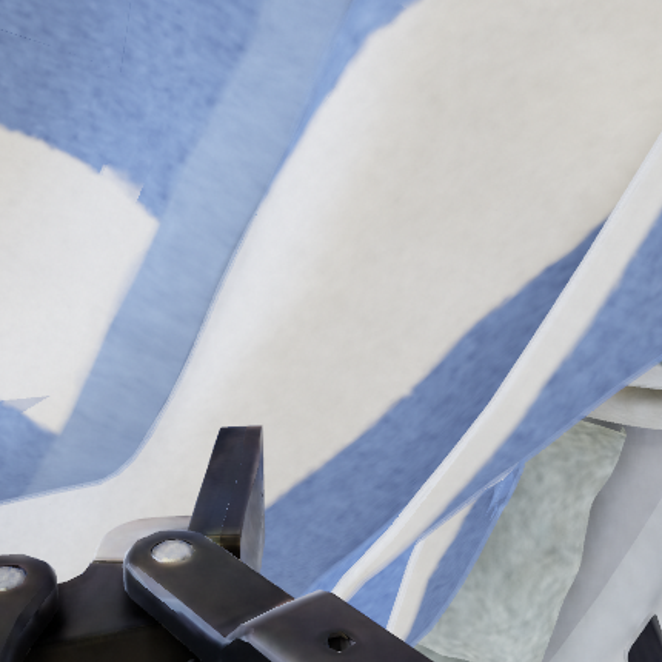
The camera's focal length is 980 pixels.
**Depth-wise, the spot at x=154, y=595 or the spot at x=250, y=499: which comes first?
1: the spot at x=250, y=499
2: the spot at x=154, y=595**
2: the spot at x=154, y=595

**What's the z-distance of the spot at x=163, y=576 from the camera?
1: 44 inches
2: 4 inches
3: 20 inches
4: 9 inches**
2: 4 inches

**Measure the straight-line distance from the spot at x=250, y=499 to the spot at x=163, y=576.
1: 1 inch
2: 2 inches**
1: 1 inch

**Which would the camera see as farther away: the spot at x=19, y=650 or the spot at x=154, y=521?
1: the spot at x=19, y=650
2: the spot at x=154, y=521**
2: the spot at x=154, y=521

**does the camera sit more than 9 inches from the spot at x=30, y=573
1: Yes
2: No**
2: No

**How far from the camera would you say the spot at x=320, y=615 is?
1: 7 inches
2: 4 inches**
2: 4 inches

